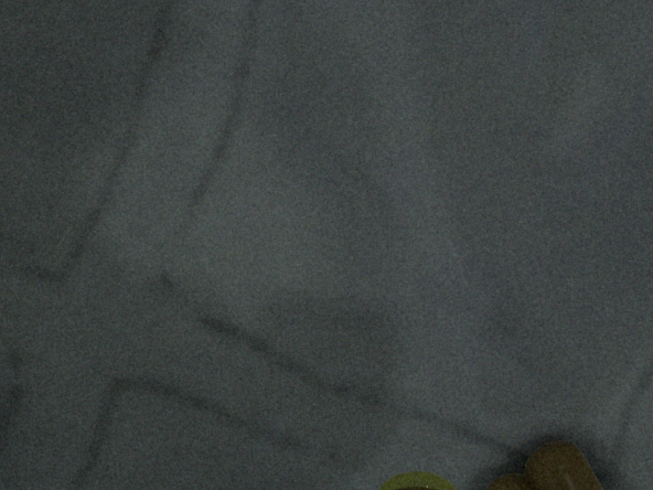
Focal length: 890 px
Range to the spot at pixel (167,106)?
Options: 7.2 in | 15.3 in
7.2 in
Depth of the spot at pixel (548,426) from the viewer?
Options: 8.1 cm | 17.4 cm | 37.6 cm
17.4 cm
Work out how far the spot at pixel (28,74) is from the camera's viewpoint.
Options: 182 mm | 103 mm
182 mm
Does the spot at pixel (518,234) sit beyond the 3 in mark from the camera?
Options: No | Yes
Yes
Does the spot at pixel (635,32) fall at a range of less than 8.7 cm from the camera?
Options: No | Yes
No
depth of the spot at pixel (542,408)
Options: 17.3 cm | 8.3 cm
17.3 cm
